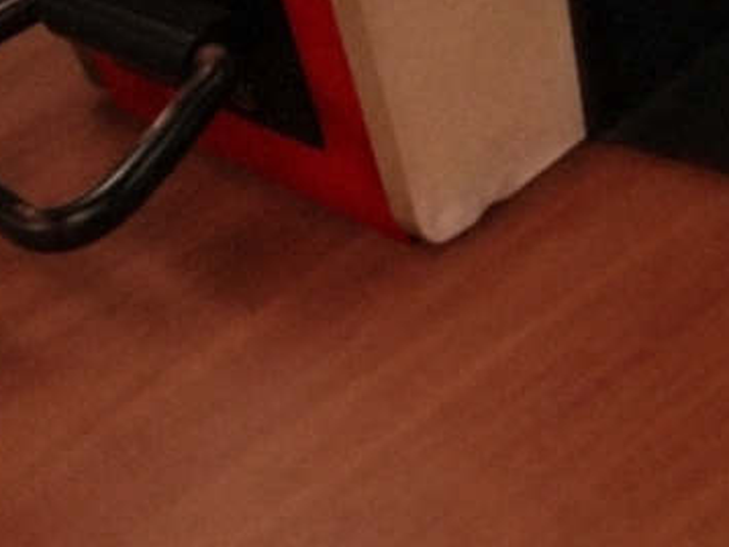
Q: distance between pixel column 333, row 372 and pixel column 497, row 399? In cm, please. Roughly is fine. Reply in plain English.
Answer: My estimate is 3 centimetres.
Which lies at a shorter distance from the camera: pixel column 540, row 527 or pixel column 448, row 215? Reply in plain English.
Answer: Pixel column 540, row 527 is closer.
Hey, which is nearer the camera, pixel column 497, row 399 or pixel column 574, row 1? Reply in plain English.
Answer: Pixel column 497, row 399 sits closer.
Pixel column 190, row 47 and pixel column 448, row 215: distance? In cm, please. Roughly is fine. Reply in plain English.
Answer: 6 centimetres
